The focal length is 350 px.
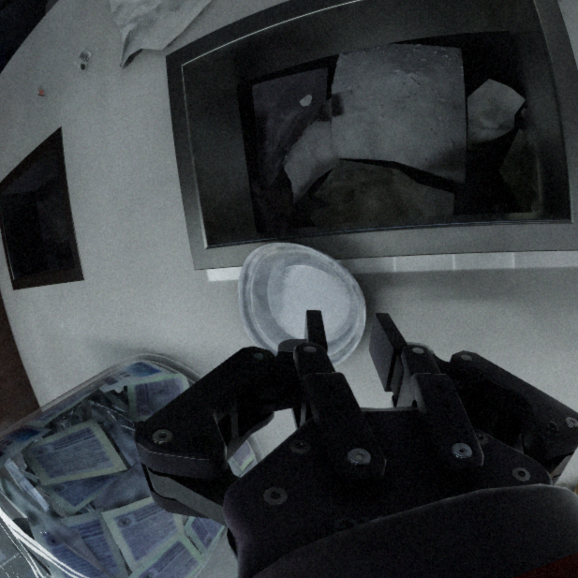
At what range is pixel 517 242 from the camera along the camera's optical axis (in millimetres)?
173

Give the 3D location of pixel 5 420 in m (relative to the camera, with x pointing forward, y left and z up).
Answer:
(0.518, 0.576, -0.259)

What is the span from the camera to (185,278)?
0.292 m

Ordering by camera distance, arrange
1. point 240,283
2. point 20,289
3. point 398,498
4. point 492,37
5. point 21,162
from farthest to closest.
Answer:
point 20,289 → point 21,162 → point 492,37 → point 240,283 → point 398,498

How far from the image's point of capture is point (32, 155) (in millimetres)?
368

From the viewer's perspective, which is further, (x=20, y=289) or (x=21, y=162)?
(x=20, y=289)

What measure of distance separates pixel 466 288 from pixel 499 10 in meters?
0.201

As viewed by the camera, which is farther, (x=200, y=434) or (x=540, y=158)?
(x=540, y=158)

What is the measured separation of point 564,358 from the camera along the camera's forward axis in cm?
17.5

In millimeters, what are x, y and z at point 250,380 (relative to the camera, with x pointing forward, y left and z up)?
(108, 12, -29)

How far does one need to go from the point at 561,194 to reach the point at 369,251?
0.130 m

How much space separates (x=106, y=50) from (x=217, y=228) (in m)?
0.232

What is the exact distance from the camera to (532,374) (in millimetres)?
187

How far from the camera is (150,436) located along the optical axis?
0.252ft

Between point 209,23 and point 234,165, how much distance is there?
0.130 metres

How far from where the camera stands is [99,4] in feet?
0.848

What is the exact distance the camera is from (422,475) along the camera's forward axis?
0.232 feet
